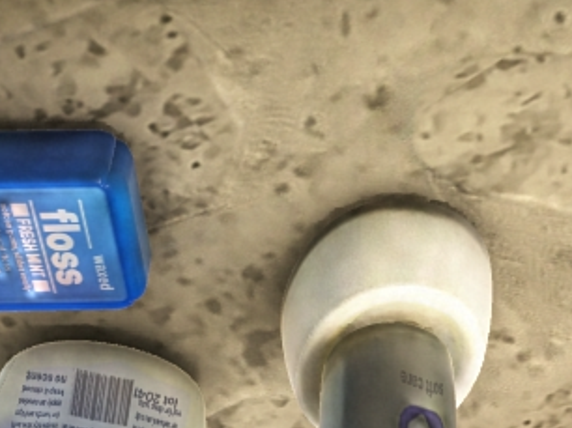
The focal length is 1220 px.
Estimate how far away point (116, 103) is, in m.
0.251
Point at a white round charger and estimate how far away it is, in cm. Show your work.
Pixel: (421, 242)
Edge pixels: (280, 324), (491, 292)
Size in the image = √((491 − 280)² + (324 − 292)²) = 213 px
Actual size ≈ 4.9 cm
Depth = focal length × actual size / size in the image = 1220 × 4.9 / 213 = 28.1 cm
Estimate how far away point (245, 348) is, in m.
0.303
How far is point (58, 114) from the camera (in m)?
0.253
